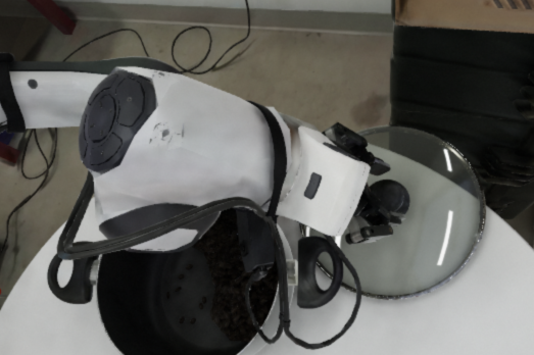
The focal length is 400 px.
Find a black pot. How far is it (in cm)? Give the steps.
Location: (132, 297)
Edges: (116, 348), (202, 253)
Size in the image = √((202 - 116)² + (348 - 253)²) = 128 px
True size ≈ 17.6 cm
Distance = focal length × true size / size in the image = 400 × 17.6 / 128 = 55.0 cm
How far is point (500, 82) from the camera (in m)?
0.567
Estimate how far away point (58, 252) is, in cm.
27.4
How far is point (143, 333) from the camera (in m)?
0.556
